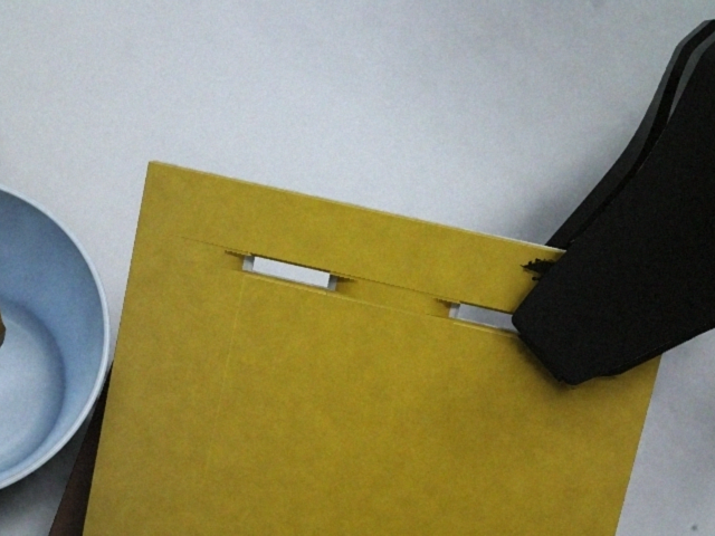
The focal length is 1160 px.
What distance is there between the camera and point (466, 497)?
0.262 m

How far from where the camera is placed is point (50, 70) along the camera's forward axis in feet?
1.201

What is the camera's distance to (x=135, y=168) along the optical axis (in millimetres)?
365

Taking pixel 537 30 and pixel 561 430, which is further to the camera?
pixel 537 30

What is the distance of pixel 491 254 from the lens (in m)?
0.253

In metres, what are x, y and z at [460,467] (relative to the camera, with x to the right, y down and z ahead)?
(0.023, 0.045, 0.261)

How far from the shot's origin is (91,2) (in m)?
0.375

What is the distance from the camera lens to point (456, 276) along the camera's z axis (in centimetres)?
25.5

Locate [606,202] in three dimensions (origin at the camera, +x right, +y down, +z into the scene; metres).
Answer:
(0.055, -0.014, 0.257)

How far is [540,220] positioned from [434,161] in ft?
0.136

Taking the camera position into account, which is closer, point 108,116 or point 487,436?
point 487,436

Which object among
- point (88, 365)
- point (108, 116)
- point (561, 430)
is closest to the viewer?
point (561, 430)

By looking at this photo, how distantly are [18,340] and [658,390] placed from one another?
207 millimetres

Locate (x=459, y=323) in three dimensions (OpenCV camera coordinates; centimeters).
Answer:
(2.3, 1.2, 25.7)

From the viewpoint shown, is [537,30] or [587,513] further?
[537,30]

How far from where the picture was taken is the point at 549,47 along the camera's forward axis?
1.349ft

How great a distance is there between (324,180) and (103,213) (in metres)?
0.072

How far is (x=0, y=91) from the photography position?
361 millimetres

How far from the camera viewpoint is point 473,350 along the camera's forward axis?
0.842 feet

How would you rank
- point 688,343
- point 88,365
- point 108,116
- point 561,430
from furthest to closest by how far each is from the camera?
point 688,343
point 108,116
point 88,365
point 561,430

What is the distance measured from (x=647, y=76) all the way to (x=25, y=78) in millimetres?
216

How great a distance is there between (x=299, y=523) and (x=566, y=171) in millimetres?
183

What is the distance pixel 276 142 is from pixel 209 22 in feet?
0.152
